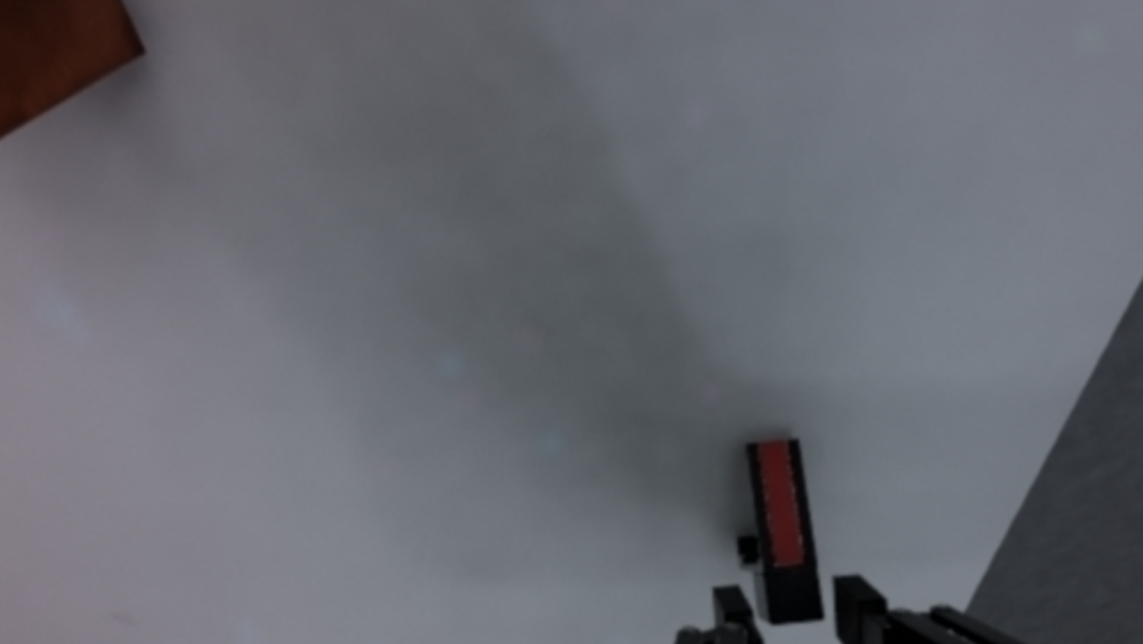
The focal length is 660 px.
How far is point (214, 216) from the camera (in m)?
0.143
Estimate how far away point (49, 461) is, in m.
0.187
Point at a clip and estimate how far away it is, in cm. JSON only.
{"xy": [784, 578], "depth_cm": 18.9}
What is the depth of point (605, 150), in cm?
14.0
